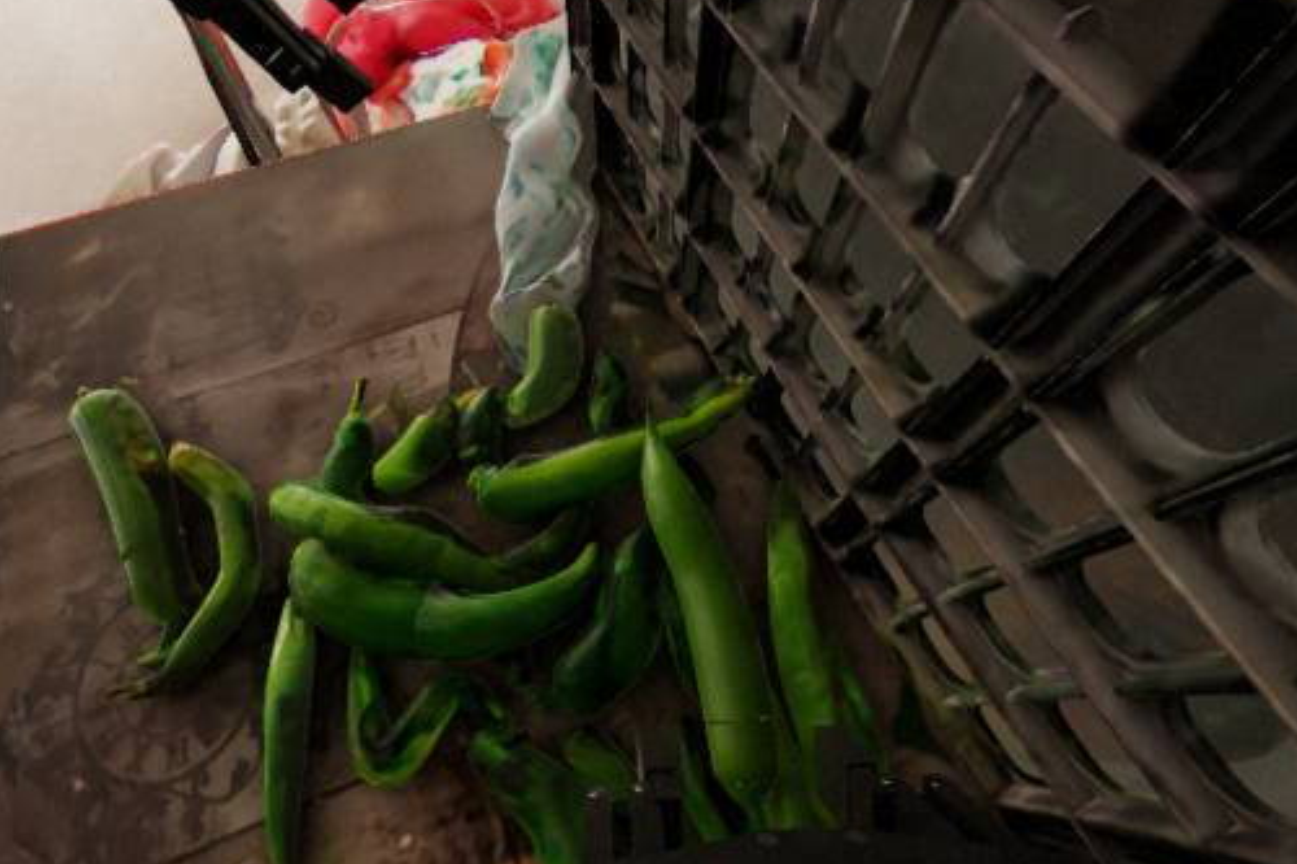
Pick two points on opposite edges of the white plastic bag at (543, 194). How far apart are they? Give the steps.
True size: about 5.3 cm
Edges: (498, 195), (591, 193)
Size in the image = sqrt((591 - 498)^2 + (195 - 193)^2) = 93 px
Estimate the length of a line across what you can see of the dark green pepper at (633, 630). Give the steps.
True size: about 2.7 cm
Edges: (594, 609), (658, 643)
Size in the image = sqrt((658 - 594)^2 + (643 - 609)^2) = 72 px
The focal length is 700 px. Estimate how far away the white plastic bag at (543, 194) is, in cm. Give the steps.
Depth = focal length * true size / size in the image = 700 * 5.3 / 93 = 39.9 cm
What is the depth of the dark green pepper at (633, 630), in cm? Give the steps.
Depth = focal length * true size / size in the image = 700 * 2.7 / 72 = 26.3 cm
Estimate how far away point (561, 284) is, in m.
0.351
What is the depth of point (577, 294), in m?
0.354
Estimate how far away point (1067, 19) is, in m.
0.109
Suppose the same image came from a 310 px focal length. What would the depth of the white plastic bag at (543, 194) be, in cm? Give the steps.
Depth = focal length * true size / size in the image = 310 * 5.3 / 93 = 17.7 cm
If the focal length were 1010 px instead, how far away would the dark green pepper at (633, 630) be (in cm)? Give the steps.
Depth = focal length * true size / size in the image = 1010 * 2.7 / 72 = 37.9 cm
